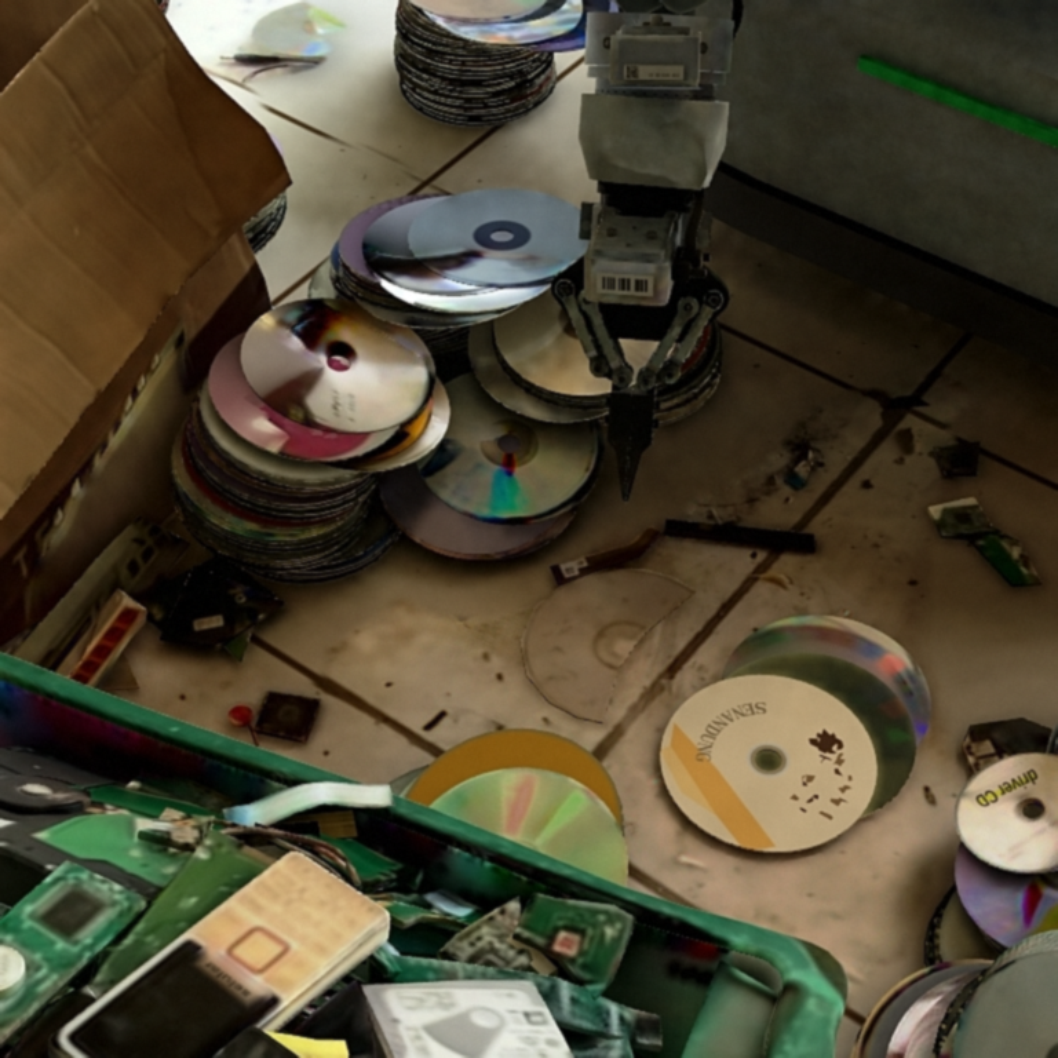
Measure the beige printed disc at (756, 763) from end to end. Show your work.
Physical size: about 12.0 cm
Edge pixels: (660, 763), (875, 763)
Size in pixels = 875 - 660 = 215 px
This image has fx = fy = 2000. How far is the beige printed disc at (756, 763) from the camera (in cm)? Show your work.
Depth = focal length * physical size / size in pixels = 2000 * 12.0 / 215 = 111.6 cm
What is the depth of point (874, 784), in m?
1.10
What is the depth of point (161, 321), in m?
1.18
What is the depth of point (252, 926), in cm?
66.9
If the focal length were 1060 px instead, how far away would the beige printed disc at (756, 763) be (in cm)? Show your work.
Depth = focal length * physical size / size in pixels = 1060 * 12.0 / 215 = 59.2 cm
